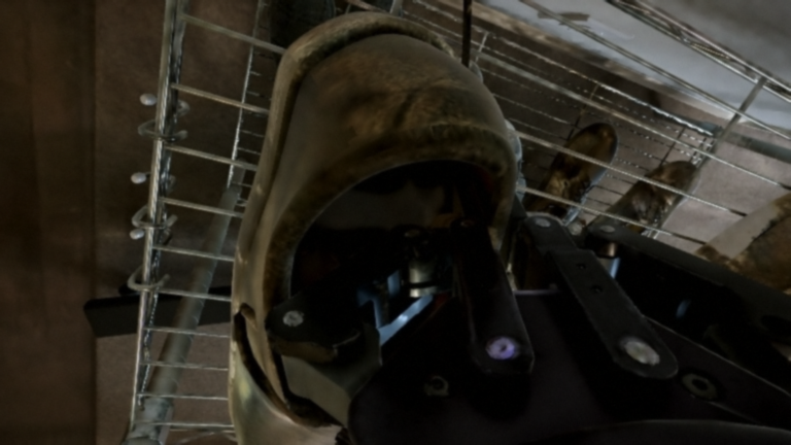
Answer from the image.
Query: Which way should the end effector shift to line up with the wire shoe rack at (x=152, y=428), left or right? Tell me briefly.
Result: From what I can see, left.
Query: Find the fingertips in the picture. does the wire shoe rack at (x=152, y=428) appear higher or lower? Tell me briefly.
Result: The wire shoe rack at (x=152, y=428) is lower in the picture.
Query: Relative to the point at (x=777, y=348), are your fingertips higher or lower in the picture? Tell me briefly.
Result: In the picture, the fingertips appear higher than the point at (x=777, y=348).
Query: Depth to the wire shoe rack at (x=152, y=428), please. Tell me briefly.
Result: About 28.4 cm.
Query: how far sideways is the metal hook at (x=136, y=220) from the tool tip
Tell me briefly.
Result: It comes to 17.4 cm left.
